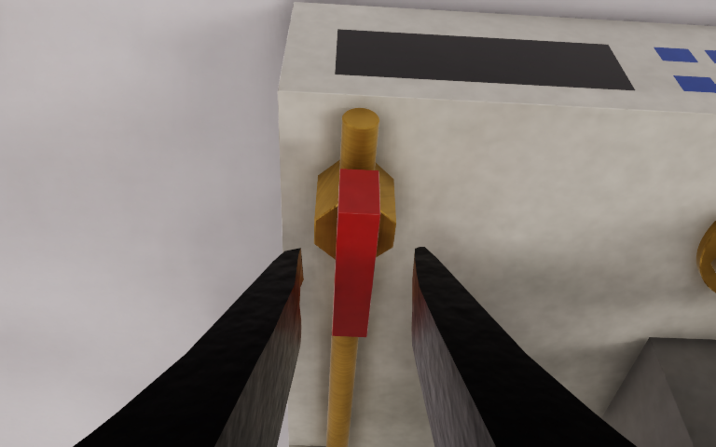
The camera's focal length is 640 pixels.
**Question:** would 4.1 inches of forward travel leave the gripper short of pixel column 62, row 433
**Answer:** no

**Question:** Where does pixel column 89, row 333 sit laterally compared with the fingertips?
**Answer:** 4.4 inches left

**Question:** Is pixel column 62, row 433 on the left or right of the gripper as seen in the photo?
**Answer:** left

**Question:** Should the end effector go left or right so it's aligned with pixel column 422, row 191?
**Answer:** right

**Question:** how far is pixel column 422, row 191 in front of gripper along the direction its pointing
**Answer:** roughly 0.9 inches

**Question:** Please estimate how far pixel column 89, row 333 lies ahead of the gripper tips along its pointing axis.
**Answer:** roughly 2.8 inches

